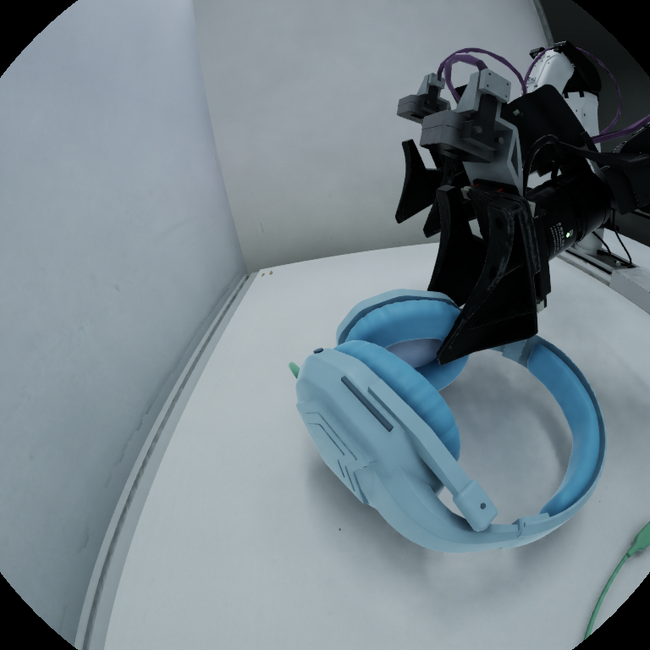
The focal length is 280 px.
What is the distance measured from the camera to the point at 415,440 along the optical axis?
98 mm

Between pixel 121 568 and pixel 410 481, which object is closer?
pixel 410 481

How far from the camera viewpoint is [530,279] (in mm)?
142

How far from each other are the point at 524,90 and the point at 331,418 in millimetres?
402

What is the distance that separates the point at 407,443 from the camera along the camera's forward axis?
3.98 inches

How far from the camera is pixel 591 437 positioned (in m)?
0.104

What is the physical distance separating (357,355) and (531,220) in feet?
0.417

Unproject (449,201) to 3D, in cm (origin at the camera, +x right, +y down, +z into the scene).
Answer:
(9.5, -9.4, 18.6)

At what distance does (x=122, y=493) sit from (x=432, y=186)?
53.5 cm

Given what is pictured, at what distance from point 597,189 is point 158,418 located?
1.639 feet

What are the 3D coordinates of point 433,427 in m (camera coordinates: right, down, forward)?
(0.047, 0.044, 0.109)

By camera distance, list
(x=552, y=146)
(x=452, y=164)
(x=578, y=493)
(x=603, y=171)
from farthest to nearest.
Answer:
1. (x=452, y=164)
2. (x=552, y=146)
3. (x=603, y=171)
4. (x=578, y=493)

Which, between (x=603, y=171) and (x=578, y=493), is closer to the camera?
(x=578, y=493)

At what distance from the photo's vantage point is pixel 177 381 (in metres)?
0.348

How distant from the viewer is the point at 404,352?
213mm

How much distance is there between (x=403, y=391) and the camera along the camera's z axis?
4.67 inches

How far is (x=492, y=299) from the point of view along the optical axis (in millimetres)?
168
